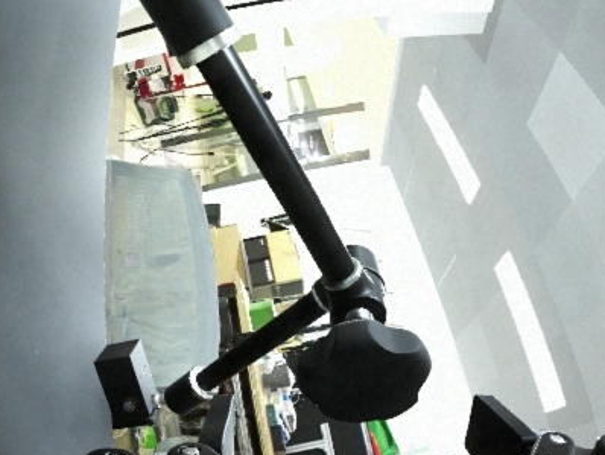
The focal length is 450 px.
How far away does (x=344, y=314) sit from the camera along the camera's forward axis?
0.267 meters

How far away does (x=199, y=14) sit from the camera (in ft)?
0.586

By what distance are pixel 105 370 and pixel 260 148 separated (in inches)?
10.23

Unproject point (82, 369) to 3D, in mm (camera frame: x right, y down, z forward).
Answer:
(-180, 113, 326)

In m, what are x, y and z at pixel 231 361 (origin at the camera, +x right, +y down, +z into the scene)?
(-0.056, 0.107, 0.346)

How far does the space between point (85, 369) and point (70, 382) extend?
34 millimetres

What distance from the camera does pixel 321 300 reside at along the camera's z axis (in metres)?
0.305

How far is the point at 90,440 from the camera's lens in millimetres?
299

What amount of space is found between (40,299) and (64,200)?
115mm

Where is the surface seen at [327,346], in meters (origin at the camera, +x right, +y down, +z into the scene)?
(0.013, 0.059, 0.219)

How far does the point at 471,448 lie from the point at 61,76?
0.466 m

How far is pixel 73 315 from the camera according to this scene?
335 mm

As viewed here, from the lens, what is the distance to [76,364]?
1.040 ft

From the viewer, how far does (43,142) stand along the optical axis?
1.112ft

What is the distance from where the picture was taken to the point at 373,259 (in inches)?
11.87

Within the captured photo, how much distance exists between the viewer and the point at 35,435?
22.6 cm

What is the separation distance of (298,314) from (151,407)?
0.178 metres
